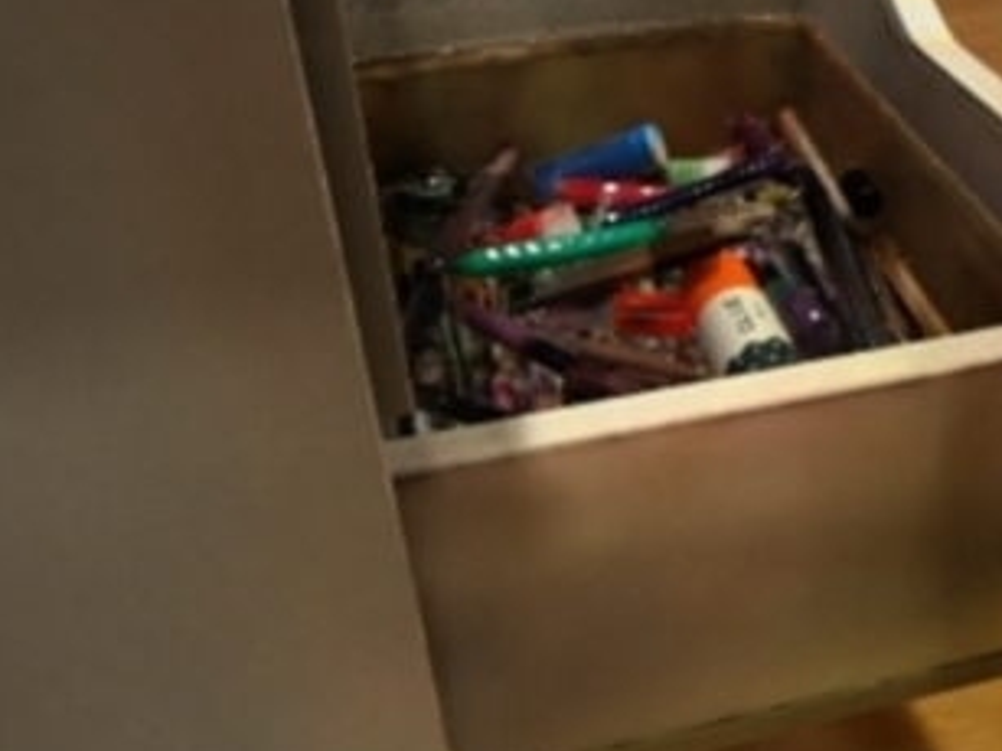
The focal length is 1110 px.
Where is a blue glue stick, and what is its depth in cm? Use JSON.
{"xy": [618, 158], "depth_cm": 42.3}
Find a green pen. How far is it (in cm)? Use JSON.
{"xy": [572, 253], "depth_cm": 37.6}
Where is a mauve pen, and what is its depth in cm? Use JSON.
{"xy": [520, 337], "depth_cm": 34.9}
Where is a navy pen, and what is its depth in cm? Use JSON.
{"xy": [729, 181], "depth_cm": 40.8}
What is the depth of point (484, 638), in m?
0.278
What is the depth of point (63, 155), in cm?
15.4
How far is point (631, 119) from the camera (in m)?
0.464
